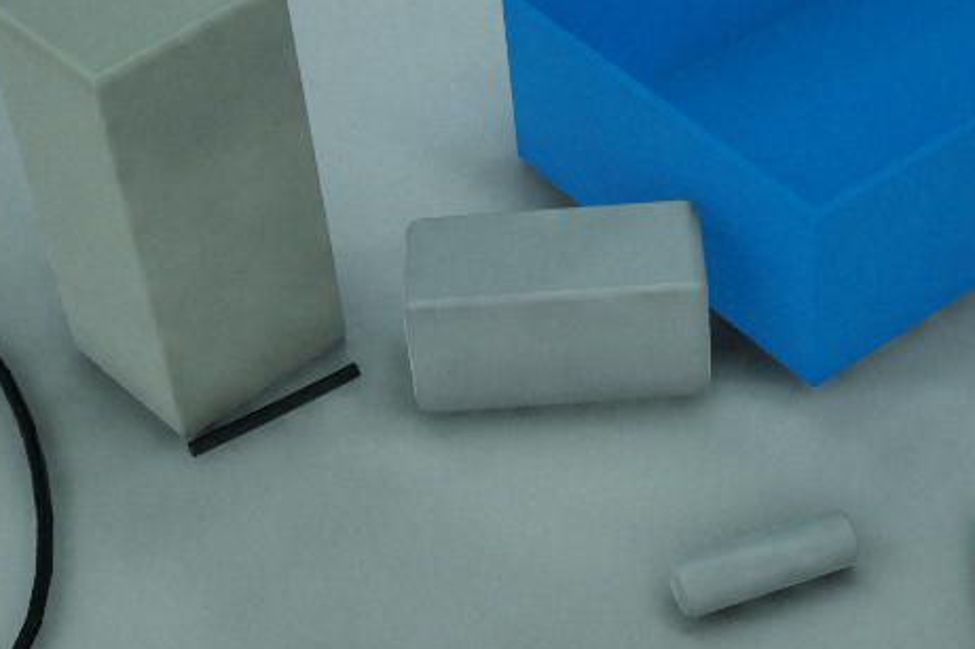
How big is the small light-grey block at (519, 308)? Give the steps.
Actual size: about 8.7 cm
Endpoints: (404, 317), (708, 295)
Size in the image = sqrt((708 - 404)^2 + (317 - 295)^2) = 305 px
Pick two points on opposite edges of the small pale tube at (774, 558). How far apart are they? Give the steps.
Actual size: about 5.2 cm
Endpoints: (672, 592), (856, 531)
Size in the image = sqrt((856 - 672)^2 + (592 - 531)^2) = 194 px
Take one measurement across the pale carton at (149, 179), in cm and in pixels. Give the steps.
Actual size: about 8.7 cm
Endpoints: (36, 213), (310, 132)
Size in the image = sqrt((310 - 36)^2 + (213 - 132)^2) = 286 px
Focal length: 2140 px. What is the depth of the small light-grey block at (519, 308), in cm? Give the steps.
Depth = focal length * actual size / size in the image = 2140 * 8.7 / 305 = 61.0 cm
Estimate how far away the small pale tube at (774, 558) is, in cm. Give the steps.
Depth = focal length * actual size / size in the image = 2140 * 5.2 / 194 = 57.4 cm
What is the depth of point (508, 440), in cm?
63.0
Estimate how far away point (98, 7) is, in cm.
57.6
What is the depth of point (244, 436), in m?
0.638
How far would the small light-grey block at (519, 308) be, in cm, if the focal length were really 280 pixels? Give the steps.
Depth = focal length * actual size / size in the image = 280 * 8.7 / 305 = 8.0 cm
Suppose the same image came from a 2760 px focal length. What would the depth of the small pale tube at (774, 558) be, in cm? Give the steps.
Depth = focal length * actual size / size in the image = 2760 * 5.2 / 194 = 74.0 cm
